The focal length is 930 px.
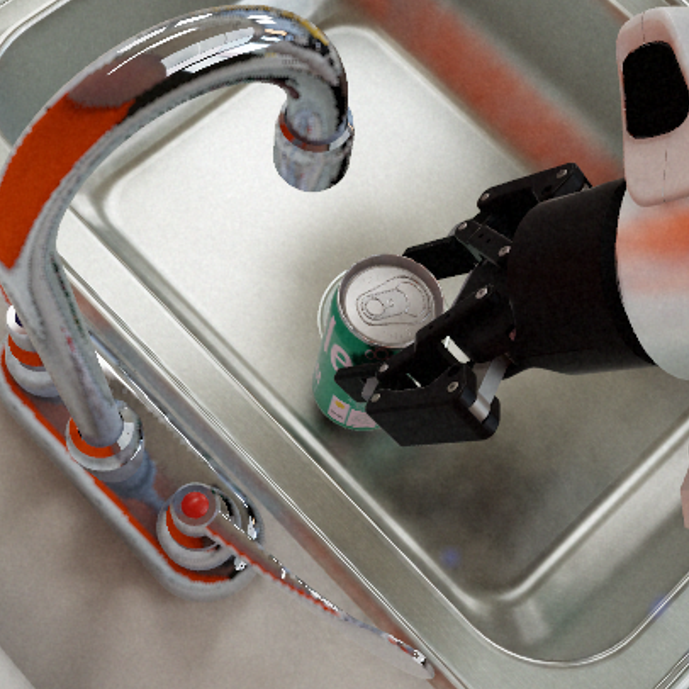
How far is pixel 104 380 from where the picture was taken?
0.315 metres

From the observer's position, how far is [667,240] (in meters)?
0.324

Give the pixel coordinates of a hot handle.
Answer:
(190,530)

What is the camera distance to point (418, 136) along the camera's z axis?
0.631 m

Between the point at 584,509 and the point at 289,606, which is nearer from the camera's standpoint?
the point at 289,606

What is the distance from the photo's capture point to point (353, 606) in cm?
40.1

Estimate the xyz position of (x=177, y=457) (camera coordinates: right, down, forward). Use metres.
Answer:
(-0.072, 0.049, 0.398)

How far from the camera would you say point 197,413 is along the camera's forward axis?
0.425 metres

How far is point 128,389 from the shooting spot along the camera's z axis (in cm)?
40.8

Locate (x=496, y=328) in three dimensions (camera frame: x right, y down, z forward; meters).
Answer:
(0.064, -0.006, 0.402)

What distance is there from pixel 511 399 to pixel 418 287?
123mm

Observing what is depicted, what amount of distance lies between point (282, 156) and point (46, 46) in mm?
307

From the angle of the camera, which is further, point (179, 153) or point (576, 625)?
point (179, 153)

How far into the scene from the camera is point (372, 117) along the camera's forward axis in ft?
2.079

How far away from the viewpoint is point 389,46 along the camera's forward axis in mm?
656

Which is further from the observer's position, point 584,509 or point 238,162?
point 238,162

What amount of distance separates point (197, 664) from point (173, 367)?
13.6 cm

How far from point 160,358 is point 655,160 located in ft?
0.748
